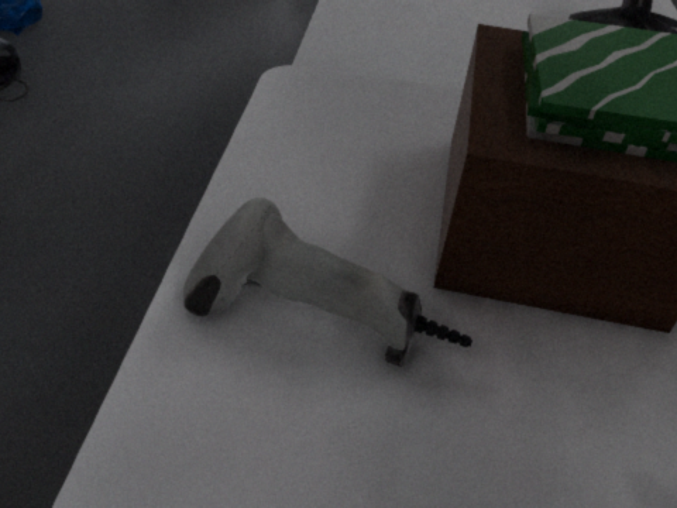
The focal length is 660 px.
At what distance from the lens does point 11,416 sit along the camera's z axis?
1239mm

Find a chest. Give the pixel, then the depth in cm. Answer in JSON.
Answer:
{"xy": [559, 226], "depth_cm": 44.5}

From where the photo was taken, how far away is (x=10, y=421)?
48.51 inches

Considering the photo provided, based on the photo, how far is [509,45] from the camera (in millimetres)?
552

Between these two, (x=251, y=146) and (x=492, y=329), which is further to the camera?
(x=251, y=146)

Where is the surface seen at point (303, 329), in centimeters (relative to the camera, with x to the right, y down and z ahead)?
(-2.4, 5.3, 46.2)

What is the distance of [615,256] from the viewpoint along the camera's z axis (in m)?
0.452

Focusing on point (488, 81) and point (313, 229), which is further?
point (313, 229)

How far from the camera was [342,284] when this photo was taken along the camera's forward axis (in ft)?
1.373

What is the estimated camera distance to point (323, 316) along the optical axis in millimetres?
473

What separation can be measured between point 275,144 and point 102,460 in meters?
0.350

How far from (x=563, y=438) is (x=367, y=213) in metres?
0.244

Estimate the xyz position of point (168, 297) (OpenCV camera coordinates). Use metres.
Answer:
(-0.123, 0.031, 0.475)

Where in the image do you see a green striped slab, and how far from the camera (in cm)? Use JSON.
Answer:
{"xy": [629, 75], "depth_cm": 46.2}

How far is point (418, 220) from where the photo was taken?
1.851 feet

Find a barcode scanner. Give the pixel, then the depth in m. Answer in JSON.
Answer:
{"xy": [212, 281], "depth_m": 0.426}

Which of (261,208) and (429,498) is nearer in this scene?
(429,498)

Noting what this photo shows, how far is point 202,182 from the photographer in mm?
1839

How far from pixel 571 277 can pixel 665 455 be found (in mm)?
129

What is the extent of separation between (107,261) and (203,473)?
1293mm
